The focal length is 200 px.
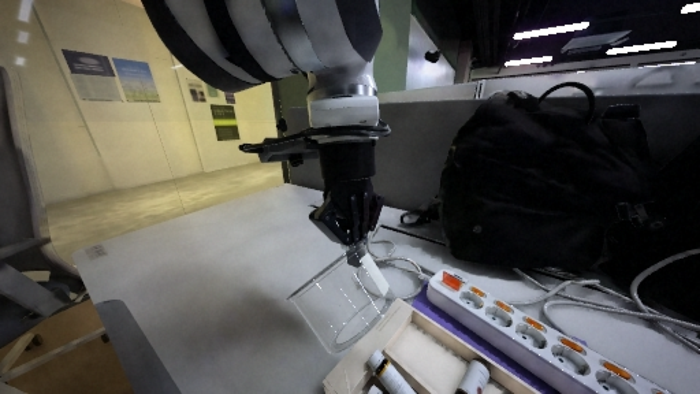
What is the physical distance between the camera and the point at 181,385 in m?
0.28

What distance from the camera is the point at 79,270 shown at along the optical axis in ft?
1.63

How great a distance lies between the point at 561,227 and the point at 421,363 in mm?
403

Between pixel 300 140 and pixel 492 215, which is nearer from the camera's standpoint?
pixel 300 140

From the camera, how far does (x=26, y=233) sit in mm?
782

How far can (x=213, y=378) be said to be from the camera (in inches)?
11.46

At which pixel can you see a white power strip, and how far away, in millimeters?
[570, 368], 282 millimeters

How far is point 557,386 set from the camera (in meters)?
0.27

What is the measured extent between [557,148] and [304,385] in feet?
2.06

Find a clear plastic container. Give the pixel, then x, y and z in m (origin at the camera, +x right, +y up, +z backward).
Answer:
(332, 312), at (-0.017, -0.114, -0.199)

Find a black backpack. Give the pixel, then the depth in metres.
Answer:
(505,177), 0.458 metres

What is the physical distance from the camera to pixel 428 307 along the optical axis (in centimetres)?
39.9

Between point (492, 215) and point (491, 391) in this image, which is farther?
point (492, 215)

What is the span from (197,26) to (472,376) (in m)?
0.47

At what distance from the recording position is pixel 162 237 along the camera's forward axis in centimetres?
63.6

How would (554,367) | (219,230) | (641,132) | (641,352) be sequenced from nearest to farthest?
(554,367), (641,352), (641,132), (219,230)

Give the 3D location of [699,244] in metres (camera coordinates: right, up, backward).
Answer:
(0.663, -0.090, -0.384)

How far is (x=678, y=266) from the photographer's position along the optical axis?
40.1 centimetres

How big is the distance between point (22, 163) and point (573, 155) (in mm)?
1658

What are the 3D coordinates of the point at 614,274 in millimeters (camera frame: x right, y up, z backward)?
(572, -167, -438)
